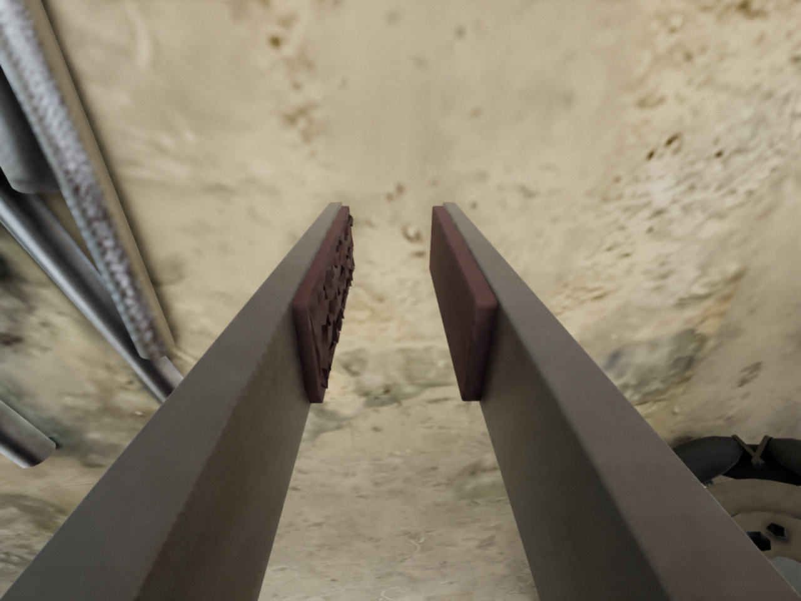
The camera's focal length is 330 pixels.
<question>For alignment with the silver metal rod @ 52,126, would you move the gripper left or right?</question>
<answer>Left.</answer>
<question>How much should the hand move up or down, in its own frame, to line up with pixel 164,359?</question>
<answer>Down 60 mm.</answer>
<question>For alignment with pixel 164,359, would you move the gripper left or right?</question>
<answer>Left.</answer>
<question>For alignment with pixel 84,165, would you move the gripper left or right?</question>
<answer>Left.</answer>
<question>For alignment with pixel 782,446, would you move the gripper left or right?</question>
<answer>Right.</answer>
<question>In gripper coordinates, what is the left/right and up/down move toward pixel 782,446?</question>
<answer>Right 210 mm, then down 125 mm.</answer>
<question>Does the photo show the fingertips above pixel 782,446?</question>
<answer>Yes.</answer>
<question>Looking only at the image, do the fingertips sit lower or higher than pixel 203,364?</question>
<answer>Higher.</answer>
